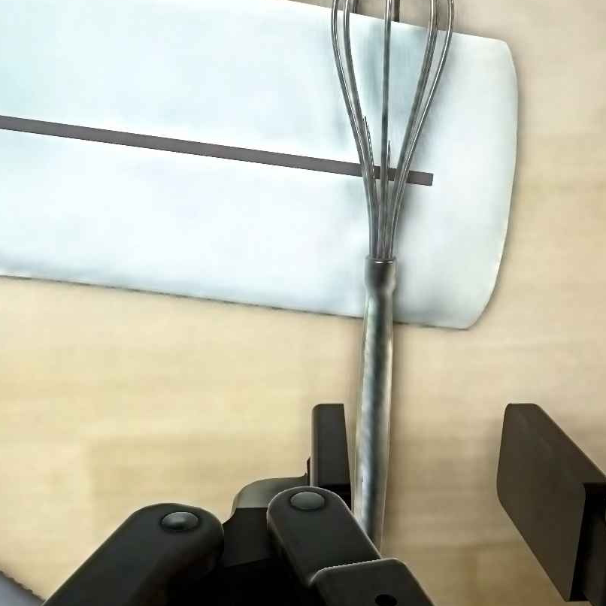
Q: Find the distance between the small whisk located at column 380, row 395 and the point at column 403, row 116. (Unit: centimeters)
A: 6.1 cm
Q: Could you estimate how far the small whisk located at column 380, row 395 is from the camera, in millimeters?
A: 187 mm
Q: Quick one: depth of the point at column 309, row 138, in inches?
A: 7.0 in
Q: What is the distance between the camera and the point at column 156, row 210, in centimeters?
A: 17.9 cm
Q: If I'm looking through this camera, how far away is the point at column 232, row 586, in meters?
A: 0.115 m
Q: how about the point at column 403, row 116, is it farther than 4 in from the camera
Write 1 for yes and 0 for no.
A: 1
